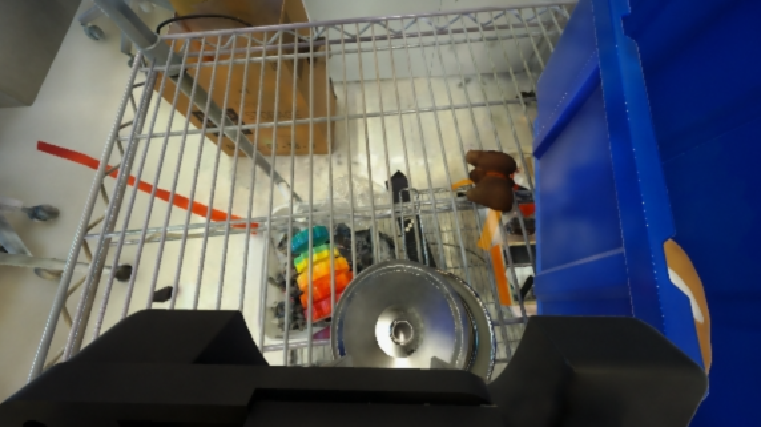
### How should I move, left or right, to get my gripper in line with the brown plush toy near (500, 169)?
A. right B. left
A.

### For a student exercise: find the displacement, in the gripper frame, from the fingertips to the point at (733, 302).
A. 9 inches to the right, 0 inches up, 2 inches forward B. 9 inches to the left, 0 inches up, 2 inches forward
A.

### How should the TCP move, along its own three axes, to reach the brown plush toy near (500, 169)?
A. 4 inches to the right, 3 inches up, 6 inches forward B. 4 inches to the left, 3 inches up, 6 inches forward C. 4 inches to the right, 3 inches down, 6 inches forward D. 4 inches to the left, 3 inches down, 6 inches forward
A.

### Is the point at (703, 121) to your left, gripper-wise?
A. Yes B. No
B.

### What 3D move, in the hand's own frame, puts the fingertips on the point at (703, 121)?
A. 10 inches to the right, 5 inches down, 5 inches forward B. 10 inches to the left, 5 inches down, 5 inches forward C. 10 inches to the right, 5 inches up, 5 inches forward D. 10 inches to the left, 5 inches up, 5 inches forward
C.

